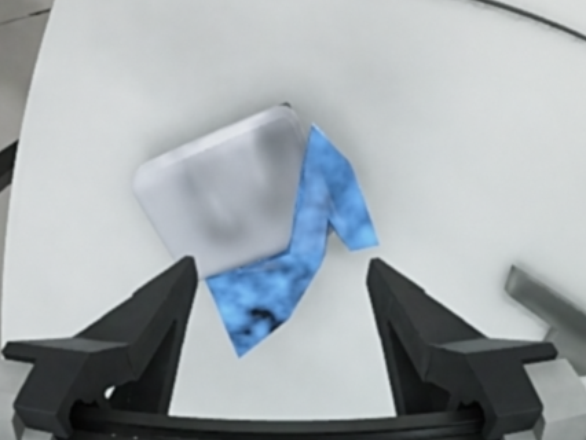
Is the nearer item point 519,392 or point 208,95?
point 519,392

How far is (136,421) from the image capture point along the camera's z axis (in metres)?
0.079

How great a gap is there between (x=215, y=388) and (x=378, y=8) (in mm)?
292

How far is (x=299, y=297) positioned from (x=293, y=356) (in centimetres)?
9.3

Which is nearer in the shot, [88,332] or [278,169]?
[88,332]

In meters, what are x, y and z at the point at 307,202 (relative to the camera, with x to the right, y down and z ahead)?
(0.007, -0.008, 0.208)

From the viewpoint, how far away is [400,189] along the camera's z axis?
248mm

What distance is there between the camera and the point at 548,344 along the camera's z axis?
0.085 metres

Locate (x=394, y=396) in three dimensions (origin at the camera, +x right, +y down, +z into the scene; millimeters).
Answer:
(33, 57, 130)

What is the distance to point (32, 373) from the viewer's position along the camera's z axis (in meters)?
0.076

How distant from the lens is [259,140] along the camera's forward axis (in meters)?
0.197

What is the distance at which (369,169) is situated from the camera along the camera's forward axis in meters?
0.242

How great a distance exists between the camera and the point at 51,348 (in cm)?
8.3

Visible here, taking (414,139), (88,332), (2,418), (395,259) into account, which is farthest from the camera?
(395,259)

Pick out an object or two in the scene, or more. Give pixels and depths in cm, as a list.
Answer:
- desk cable [571,30]: 19.7 cm
- case [271,217]: 21.6 cm

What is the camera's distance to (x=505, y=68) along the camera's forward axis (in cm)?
21.3

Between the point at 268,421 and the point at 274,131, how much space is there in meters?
0.140

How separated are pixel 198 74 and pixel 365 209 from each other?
11.0 centimetres
